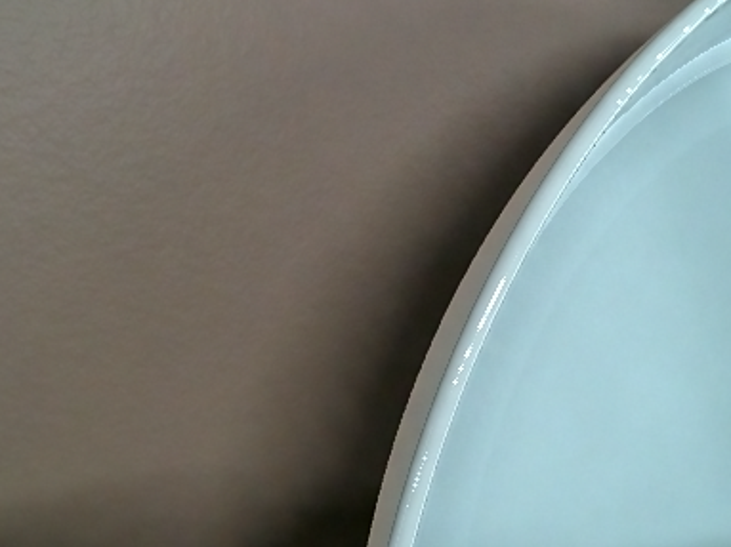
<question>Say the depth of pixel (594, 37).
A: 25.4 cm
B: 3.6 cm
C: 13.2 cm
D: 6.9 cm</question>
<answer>C</answer>
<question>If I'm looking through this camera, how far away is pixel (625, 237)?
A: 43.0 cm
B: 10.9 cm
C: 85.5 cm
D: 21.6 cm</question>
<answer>B</answer>
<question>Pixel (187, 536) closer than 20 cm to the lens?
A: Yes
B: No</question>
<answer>A</answer>
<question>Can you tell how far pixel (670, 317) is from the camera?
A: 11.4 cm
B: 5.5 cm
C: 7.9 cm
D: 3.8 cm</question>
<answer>A</answer>
